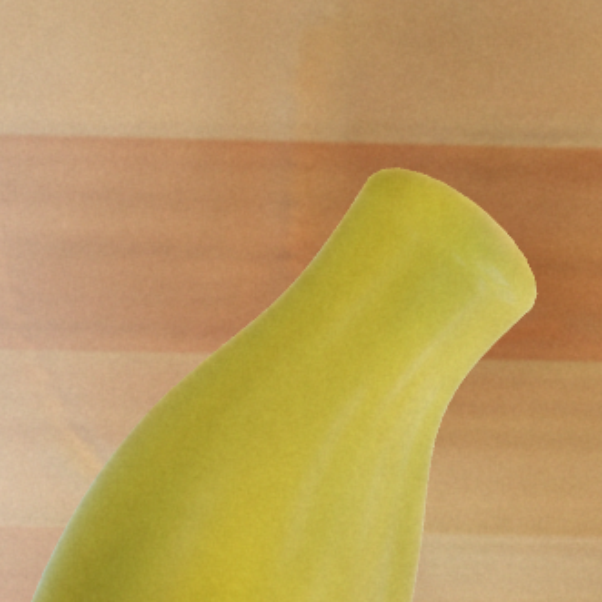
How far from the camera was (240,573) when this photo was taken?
3.39 inches

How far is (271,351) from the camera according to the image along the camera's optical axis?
0.089 m

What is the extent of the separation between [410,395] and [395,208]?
1.2 centimetres

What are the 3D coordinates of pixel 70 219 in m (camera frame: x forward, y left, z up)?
(0.170, 0.030, 0.010)

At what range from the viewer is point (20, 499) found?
190 millimetres

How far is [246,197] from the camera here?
6.68 inches

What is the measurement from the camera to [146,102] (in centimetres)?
16.3

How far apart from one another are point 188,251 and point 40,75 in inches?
1.15

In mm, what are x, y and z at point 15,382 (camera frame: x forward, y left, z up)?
(181, 39, -11)

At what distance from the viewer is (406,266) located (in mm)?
85

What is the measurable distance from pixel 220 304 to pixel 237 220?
0.040 ft

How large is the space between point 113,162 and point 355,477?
89 millimetres

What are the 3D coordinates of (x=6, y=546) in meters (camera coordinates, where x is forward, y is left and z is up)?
(0.193, 0.043, -0.036)

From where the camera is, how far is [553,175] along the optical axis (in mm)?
170

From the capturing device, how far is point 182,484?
0.088 m

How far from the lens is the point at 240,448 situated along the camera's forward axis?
0.286ft

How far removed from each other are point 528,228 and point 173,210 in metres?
0.046
